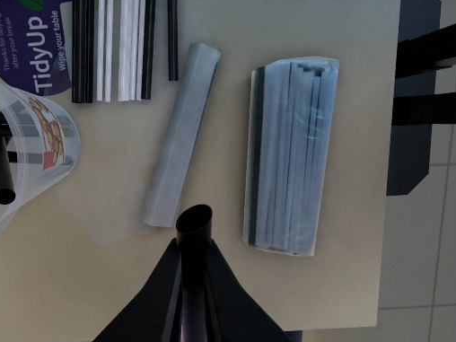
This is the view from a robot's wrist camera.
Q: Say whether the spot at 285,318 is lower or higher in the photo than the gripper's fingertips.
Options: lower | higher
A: lower
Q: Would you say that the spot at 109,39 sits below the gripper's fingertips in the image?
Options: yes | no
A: no
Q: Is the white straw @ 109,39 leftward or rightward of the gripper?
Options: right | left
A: left
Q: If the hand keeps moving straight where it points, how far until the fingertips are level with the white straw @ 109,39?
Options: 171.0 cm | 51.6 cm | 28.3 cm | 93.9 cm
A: 28.3 cm
